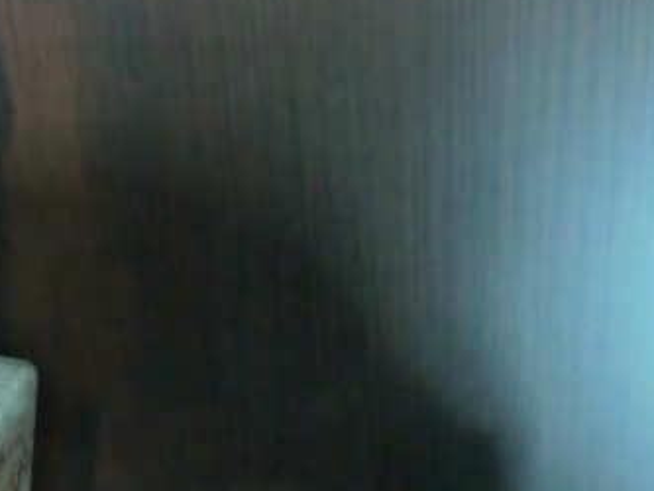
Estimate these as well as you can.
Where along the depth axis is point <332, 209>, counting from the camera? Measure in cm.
20.3

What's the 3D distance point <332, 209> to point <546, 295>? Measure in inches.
1.5

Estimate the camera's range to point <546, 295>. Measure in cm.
20.6

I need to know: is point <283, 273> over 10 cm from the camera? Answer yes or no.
Yes

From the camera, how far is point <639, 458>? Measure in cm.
21.7

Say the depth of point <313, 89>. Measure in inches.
7.7

